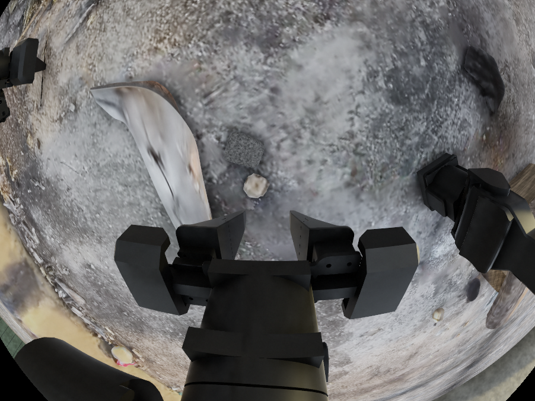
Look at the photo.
The displacement from the fingertips to the charred bark @ [493, 91] in the end-effector frame is thirty-four centimetres right, fifteen centimetres up and six centimetres forward.
Centering the tool tip on the buff pebble @ [252, 184] calls for a sideways translation of two centimetres left.
The distance between the camera and the buff pebble @ [252, 184] comes out to twenty-six centimetres.
Measured from the fingertips, the spot at [228, 69] is sixteen centimetres away.
In the gripper frame, the vertical correction needed to align with the spot at [166, 32] is nineteen centimetres up.
From the hand's current position, the spot at [166, 32] is to the left.
The gripper's remaining advance to be level with the spot at [166, 32] is seven centimetres.
